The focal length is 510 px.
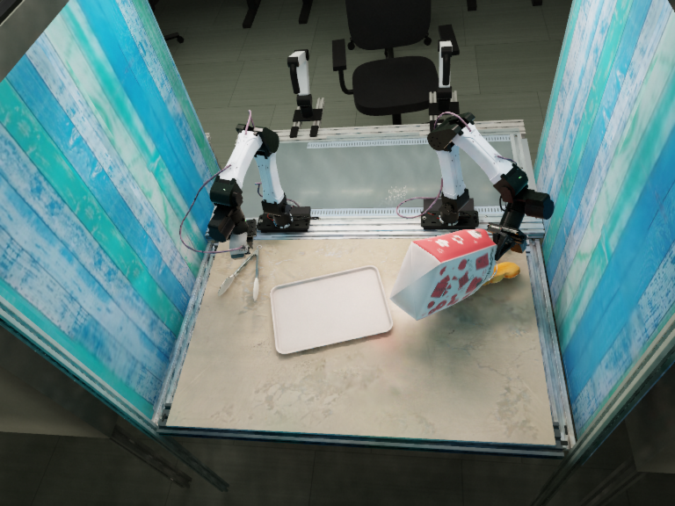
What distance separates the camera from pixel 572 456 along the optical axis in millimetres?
1329

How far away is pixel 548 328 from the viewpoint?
5.162 feet

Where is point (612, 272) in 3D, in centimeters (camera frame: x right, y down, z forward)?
(61.3, 4.4, 113.3)

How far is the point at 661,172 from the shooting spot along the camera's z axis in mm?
899

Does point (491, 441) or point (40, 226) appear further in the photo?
point (491, 441)

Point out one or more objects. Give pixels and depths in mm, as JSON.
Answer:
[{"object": "long lumpy golden bread", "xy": [503, 269], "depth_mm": 1615}, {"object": "white tray", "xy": [346, 304], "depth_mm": 1666}]

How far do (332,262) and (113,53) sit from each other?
918 millimetres

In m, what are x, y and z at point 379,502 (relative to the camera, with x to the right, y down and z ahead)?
(0.164, 0.980, 1.990)

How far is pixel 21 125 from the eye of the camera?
3.472 feet

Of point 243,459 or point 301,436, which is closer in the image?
point 301,436

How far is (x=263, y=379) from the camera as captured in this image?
154.6 cm

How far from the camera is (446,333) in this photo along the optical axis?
155.9cm

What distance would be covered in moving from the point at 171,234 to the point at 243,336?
0.41m

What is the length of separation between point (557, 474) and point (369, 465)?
31.67 inches

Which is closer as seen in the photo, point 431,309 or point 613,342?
point 613,342

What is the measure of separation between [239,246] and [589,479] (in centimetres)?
159.2

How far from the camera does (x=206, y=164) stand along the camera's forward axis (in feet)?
6.40

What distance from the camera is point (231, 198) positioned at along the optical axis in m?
1.46
